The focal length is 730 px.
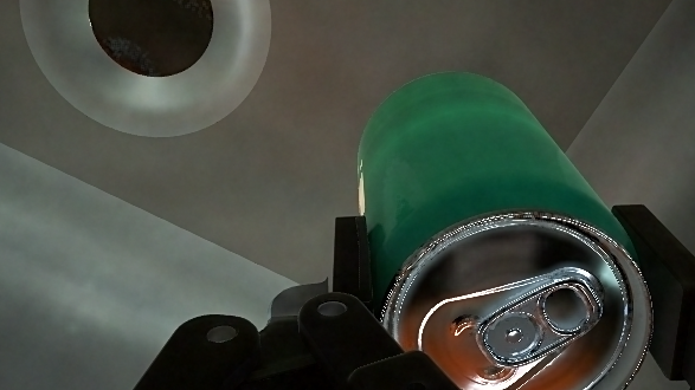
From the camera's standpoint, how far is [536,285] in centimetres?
14.0

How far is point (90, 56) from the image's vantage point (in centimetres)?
27.2

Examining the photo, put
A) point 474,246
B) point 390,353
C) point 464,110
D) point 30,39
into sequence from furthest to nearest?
1. point 30,39
2. point 464,110
3. point 474,246
4. point 390,353

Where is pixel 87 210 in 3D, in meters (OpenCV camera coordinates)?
(-0.103, 0.006, 0.288)

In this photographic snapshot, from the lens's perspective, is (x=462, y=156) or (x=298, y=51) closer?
(x=462, y=156)

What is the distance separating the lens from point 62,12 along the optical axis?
0.866 feet

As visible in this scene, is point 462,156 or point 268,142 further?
point 268,142

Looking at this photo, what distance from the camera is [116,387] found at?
0.863ft

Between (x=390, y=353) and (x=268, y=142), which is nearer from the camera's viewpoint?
(x=390, y=353)

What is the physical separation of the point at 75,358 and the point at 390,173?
0.157 metres

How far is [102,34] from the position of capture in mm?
271

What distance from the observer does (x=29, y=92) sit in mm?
272

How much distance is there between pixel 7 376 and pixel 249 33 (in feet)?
0.475

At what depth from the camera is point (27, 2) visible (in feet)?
0.852

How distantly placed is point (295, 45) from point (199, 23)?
1.47 inches

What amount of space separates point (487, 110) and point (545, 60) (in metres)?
0.099

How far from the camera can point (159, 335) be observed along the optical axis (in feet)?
0.946

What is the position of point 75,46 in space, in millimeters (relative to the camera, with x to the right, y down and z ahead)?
(-101, -55, 269)

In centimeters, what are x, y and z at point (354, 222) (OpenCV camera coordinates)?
(0.2, 0.6, 15.9)

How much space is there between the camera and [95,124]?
0.910 feet

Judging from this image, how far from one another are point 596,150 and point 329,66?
10.7 cm

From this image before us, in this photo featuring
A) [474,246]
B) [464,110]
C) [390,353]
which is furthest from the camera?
[464,110]

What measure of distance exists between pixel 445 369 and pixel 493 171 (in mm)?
41
